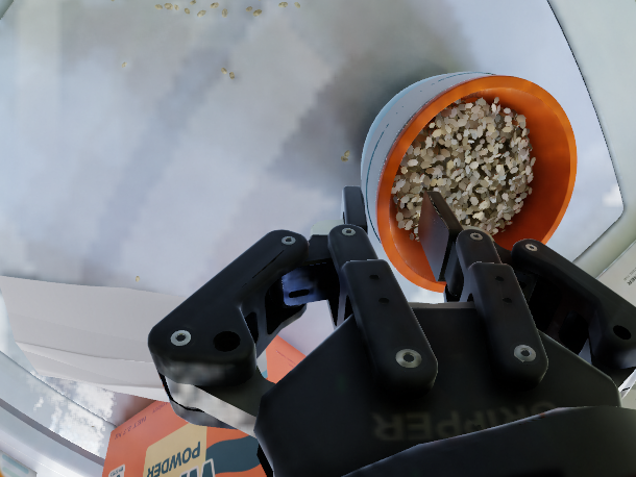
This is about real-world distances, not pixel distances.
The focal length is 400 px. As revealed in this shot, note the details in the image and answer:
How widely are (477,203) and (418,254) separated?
1.66 inches

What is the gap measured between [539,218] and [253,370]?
195mm

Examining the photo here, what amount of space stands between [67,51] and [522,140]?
25.9 centimetres

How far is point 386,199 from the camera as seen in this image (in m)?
0.174

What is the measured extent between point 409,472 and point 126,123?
8.99 inches

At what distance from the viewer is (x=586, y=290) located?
0.326ft

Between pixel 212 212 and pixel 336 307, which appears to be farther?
pixel 212 212

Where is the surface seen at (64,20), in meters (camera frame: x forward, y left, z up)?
(0.174, 0.145, 0.121)

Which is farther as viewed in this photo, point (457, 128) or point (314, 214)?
point (314, 214)

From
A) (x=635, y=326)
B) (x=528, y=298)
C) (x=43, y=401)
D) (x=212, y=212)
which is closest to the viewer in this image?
(x=635, y=326)

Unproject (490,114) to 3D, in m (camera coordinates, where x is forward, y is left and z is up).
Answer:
(0.184, -0.087, 0.062)

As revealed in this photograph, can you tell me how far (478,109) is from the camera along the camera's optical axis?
179 millimetres

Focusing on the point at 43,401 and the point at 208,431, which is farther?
the point at 43,401

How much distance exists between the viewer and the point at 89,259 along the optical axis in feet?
0.813

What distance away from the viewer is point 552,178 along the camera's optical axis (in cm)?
20.0

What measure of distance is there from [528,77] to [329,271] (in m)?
0.212

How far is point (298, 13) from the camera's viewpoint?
0.642ft

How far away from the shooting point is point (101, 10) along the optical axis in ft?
0.579

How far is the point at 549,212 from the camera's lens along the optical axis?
0.671 ft

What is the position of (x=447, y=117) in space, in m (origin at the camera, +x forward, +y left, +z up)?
(0.180, -0.062, 0.058)

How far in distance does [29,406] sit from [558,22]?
1.892ft

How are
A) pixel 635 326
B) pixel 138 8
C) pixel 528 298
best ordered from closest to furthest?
pixel 635 326 → pixel 528 298 → pixel 138 8

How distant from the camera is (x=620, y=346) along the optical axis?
79 millimetres
